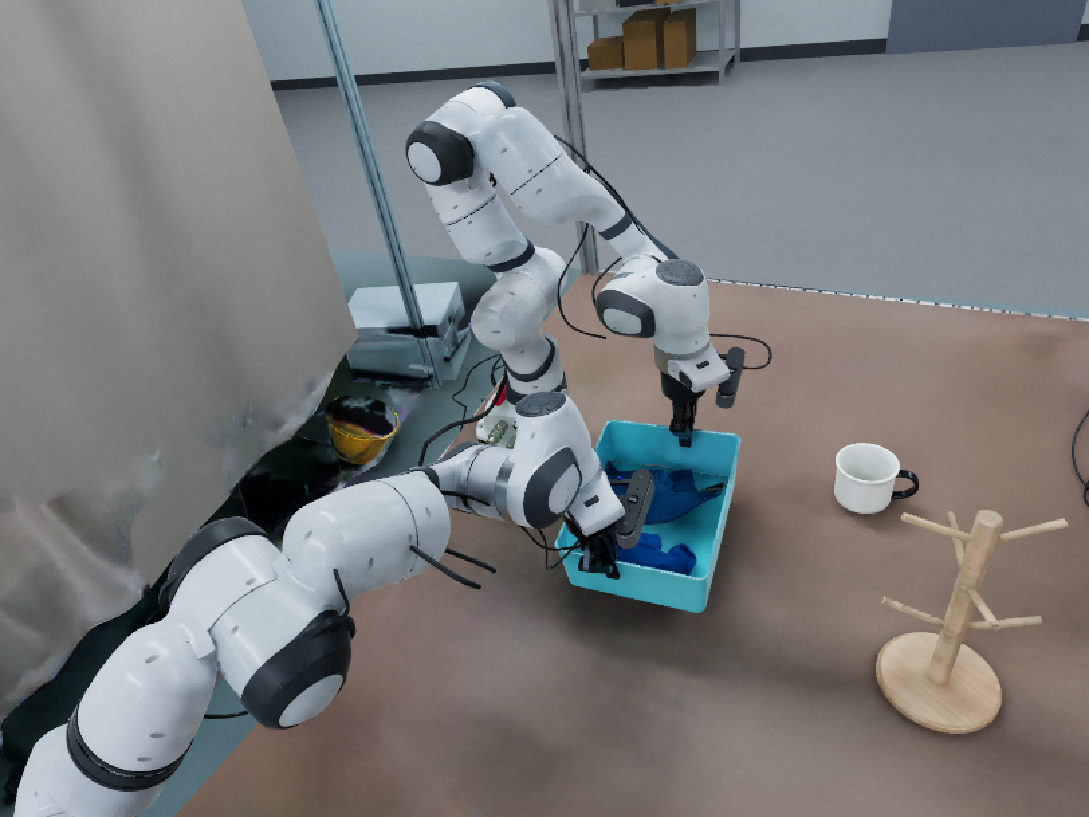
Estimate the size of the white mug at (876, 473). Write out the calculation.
Physical size: about 11.4 cm
Edge pixels: (876, 445), (876, 512)
Size in the image = 512 - 445 = 67 px
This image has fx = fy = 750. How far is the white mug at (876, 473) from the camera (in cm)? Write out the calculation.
Distance from the camera = focal length * physical size / size in the image = 750 * 11.4 / 67 = 127.6 cm
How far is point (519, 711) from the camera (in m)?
1.165
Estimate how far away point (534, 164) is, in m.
1.148
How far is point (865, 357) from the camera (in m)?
1.608
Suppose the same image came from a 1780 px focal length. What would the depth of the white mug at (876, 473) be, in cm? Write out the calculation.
Distance from the camera = focal length * physical size / size in the image = 1780 * 11.4 / 67 = 302.9 cm
